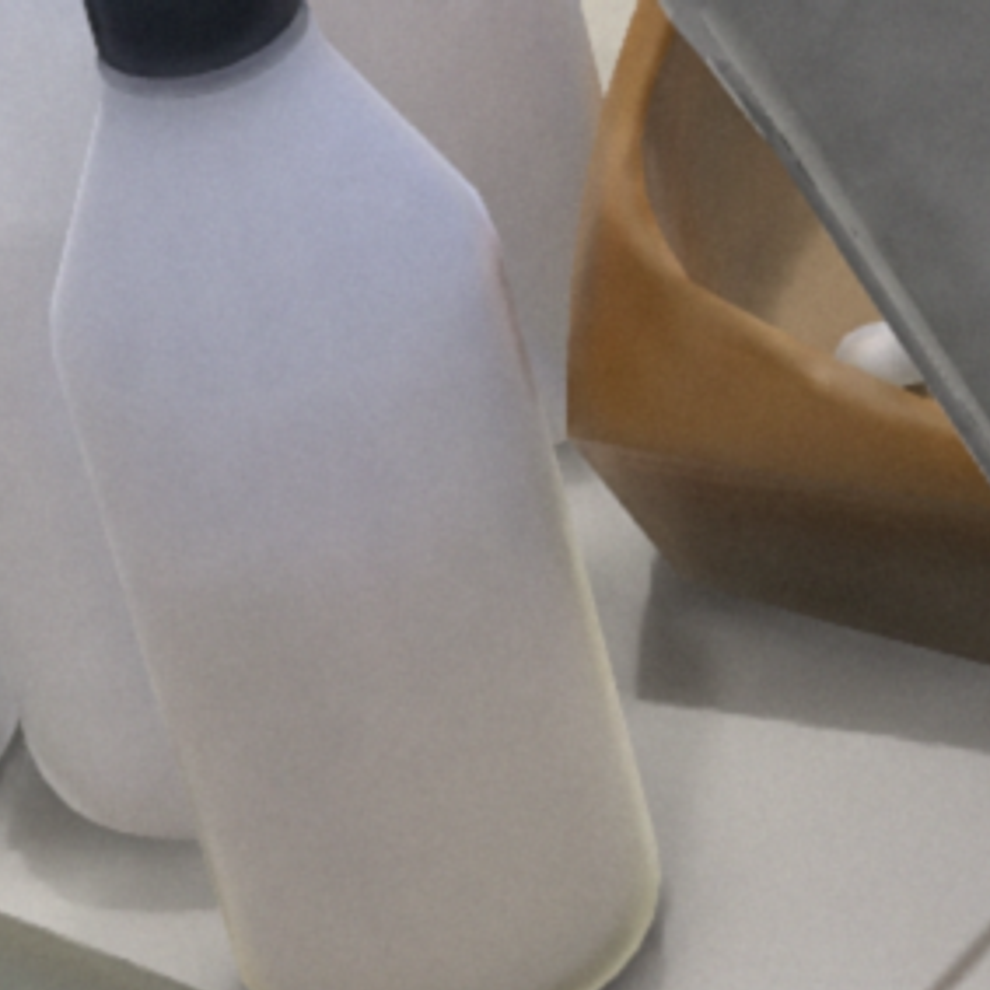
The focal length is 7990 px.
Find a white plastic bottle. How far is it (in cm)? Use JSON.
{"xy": [400, 526], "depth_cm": 88.2}
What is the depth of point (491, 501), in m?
0.888
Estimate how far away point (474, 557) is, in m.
0.889
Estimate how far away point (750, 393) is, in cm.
93.7
